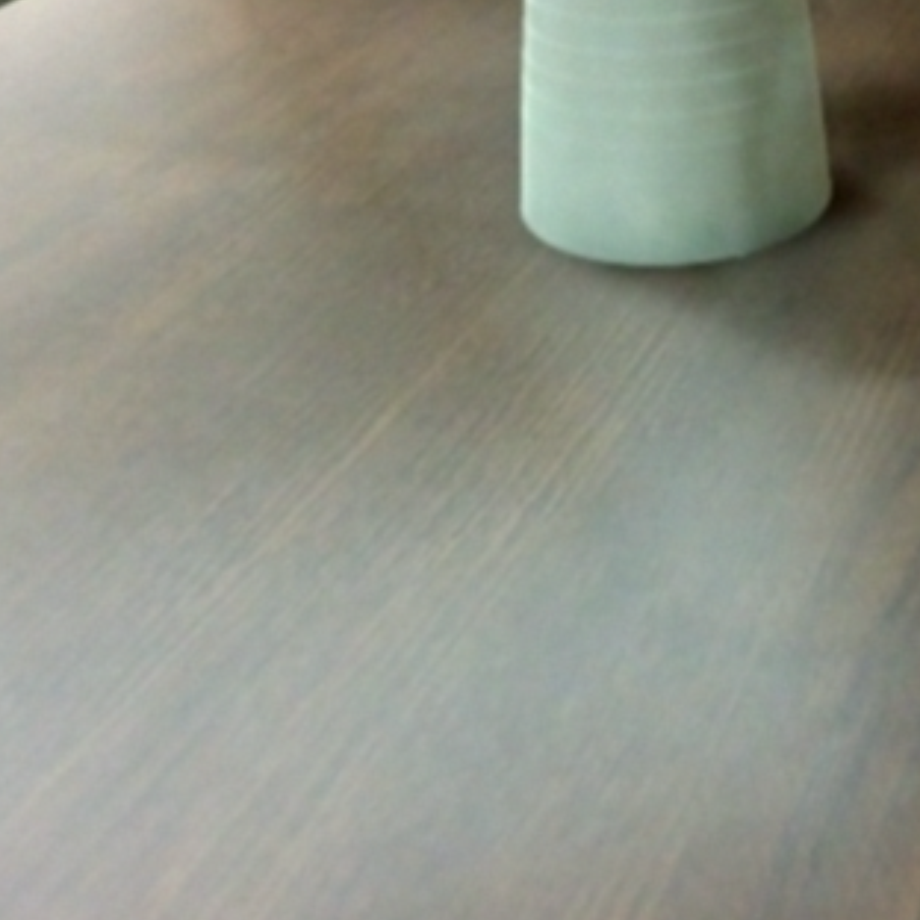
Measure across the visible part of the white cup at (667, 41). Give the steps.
Actual size ≈ 6.5 cm
Endpoints: (524, 41), (813, 41)
Apparent size = 813 − 524 = 289 px
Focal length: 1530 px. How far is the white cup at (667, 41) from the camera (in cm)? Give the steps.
Distance = focal length × actual size / apparent size = 1530 × 6.5 / 289 = 34.4 cm
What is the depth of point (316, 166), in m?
0.417
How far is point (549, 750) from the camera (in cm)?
22.4
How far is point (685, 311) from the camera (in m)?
0.330
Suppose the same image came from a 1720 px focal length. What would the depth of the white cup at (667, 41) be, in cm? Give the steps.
Distance = focal length × actual size / apparent size = 1720 × 6.5 / 289 = 38.7 cm
